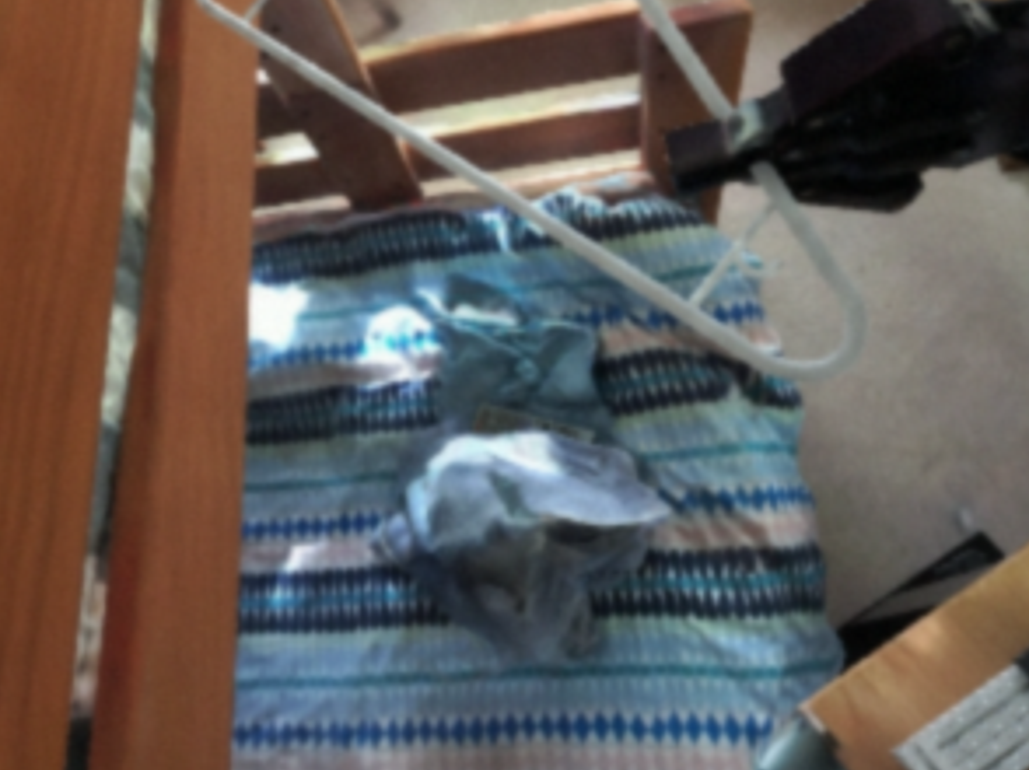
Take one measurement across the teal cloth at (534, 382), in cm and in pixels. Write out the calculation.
True span: about 25.7 cm
Opposite edges: (434, 378), (591, 385)
Apparent span = sqrt((591 - 434)^2 + (385 - 378)^2) = 157 px
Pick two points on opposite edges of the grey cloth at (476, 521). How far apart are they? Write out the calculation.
True span: about 29.8 cm
Opposite edges: (406, 484), (584, 578)
Apparent span = sqrt((584 - 406)^2 + (578 - 484)^2) = 201 px
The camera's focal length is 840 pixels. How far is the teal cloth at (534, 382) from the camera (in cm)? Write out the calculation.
Depth = focal length * true span / apparent span = 840 * 25.7 / 157 = 137.5 cm
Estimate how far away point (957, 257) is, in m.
1.88
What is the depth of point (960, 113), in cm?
29.1
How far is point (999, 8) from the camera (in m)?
0.27
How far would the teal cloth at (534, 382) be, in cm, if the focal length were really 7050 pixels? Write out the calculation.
Depth = focal length * true span / apparent span = 7050 * 25.7 / 157 = 1154.0 cm
